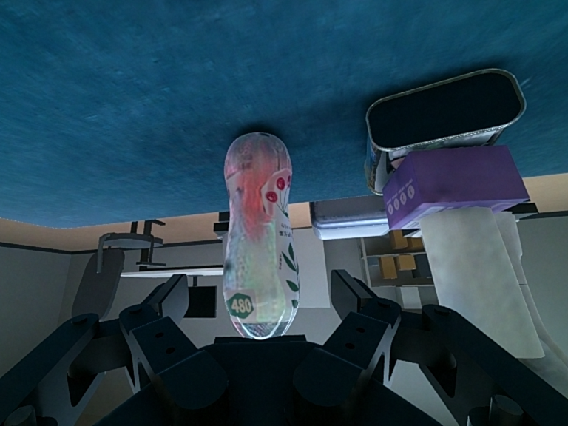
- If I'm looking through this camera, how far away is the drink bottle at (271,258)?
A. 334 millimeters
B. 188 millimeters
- B
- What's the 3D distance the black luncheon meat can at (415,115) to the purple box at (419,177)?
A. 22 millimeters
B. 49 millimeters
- B
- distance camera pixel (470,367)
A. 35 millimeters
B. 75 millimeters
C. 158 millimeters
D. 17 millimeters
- B
